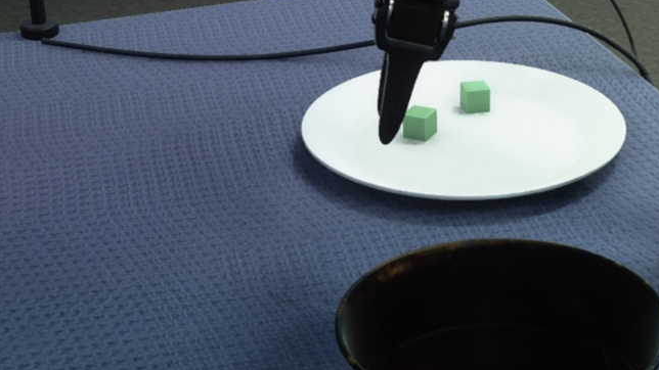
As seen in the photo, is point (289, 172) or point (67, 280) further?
point (289, 172)

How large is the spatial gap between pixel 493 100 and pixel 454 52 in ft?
0.37

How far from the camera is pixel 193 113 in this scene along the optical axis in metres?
1.26

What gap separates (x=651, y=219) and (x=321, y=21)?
0.46m

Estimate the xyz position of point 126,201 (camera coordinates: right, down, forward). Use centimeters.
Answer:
(-14.7, 1.2, 112.6)

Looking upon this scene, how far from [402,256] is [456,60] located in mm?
455

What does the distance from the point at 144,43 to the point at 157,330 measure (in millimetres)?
491

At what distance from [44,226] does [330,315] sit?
0.24 m

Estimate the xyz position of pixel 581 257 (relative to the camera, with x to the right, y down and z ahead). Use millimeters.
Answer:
(140, 40, 863)

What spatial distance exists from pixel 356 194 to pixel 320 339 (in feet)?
0.64

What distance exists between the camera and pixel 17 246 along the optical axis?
1071 millimetres

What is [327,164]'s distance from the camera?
3.694ft

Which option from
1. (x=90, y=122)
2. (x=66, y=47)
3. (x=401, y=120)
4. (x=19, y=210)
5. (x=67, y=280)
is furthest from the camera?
(x=66, y=47)

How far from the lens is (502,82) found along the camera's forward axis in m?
1.27

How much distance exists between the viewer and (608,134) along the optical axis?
117.1cm

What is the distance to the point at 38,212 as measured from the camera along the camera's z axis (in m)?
1.12

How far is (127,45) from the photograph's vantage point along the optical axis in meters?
1.40

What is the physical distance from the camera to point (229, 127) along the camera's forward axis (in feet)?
4.05

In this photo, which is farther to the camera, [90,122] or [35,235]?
[90,122]

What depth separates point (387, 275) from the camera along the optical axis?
860 millimetres

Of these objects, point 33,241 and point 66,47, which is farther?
point 66,47

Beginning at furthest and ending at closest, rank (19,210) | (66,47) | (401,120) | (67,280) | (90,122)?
(66,47)
(90,122)
(19,210)
(67,280)
(401,120)

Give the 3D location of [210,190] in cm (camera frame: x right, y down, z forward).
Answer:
(-8.7, 0.4, 113.7)
